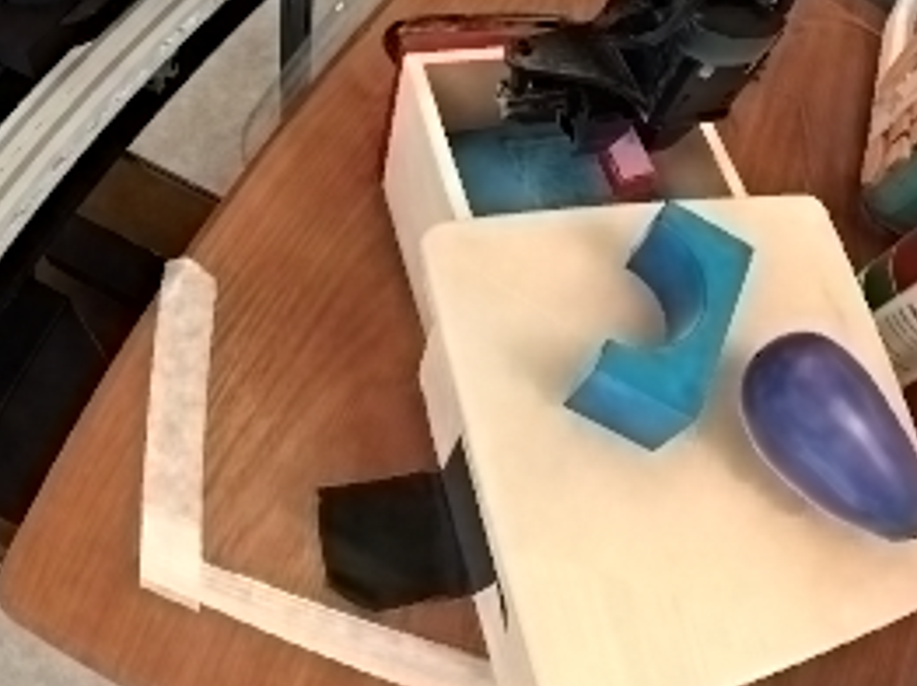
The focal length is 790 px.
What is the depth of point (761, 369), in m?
0.206
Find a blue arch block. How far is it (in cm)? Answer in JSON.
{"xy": [687, 267], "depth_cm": 21.5}
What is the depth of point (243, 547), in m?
0.277
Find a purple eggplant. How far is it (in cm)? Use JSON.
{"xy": [803, 393], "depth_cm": 19.7}
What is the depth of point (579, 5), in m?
0.413
